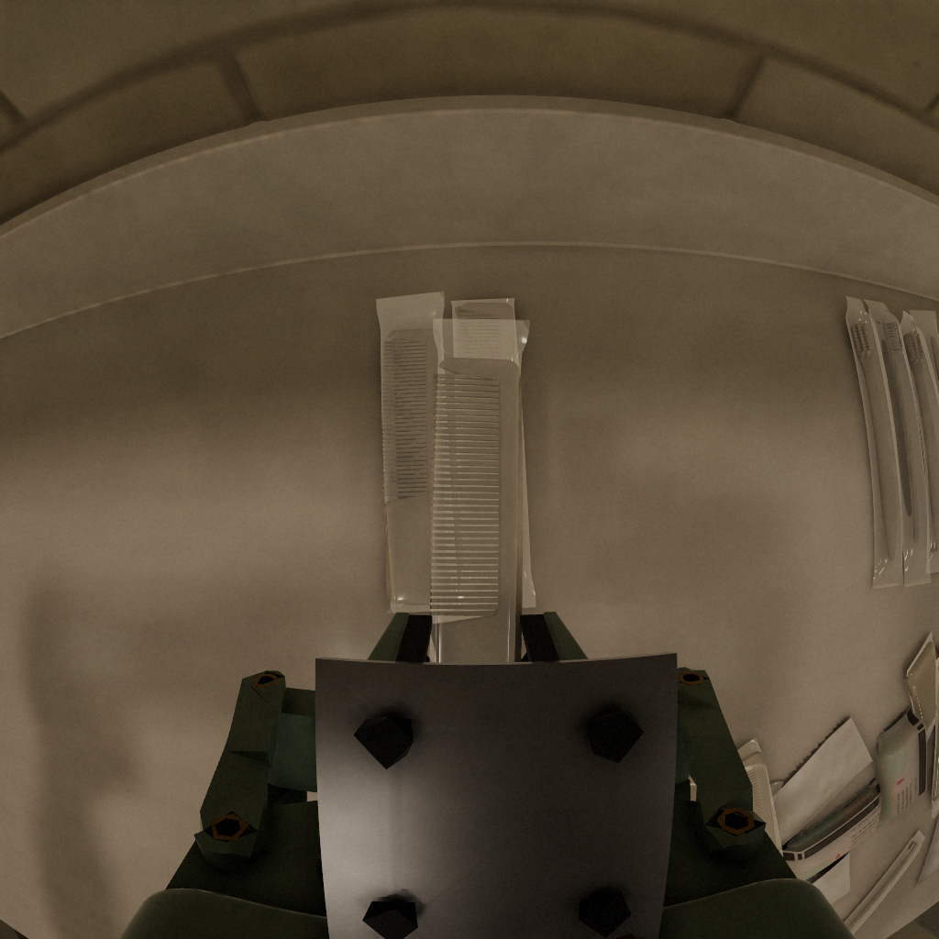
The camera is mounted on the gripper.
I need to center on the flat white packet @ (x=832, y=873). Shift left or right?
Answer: Confirmed: right.
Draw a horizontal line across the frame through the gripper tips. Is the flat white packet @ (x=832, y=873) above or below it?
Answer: The flat white packet @ (x=832, y=873) appears below the gripper tips in the frame.
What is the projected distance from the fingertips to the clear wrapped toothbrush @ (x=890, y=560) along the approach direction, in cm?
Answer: 6.3 centimeters ahead.
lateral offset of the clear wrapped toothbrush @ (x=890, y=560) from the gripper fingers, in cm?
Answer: Approximately 25.8 centimeters right.
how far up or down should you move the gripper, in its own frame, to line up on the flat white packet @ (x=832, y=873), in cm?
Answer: Shift 22.8 centimeters down.
